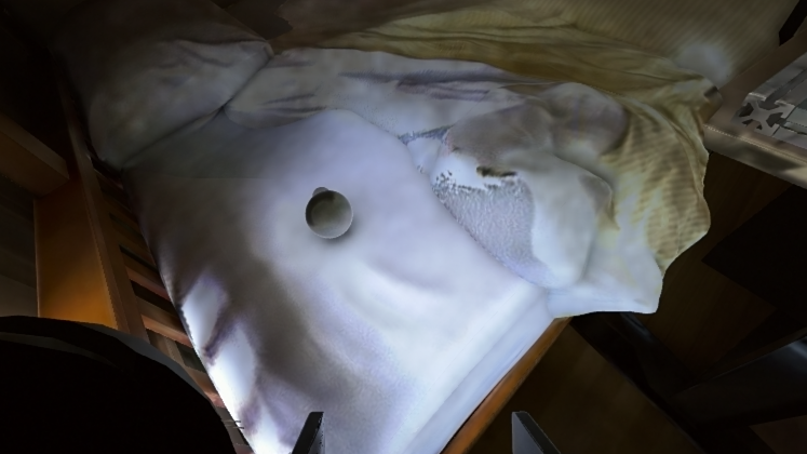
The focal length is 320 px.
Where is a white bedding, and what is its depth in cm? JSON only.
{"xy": [442, 331], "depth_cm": 33.0}
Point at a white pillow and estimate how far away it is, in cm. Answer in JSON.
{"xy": [169, 72], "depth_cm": 68.2}
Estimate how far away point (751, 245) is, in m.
0.834
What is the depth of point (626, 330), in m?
0.906
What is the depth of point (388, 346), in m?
0.330
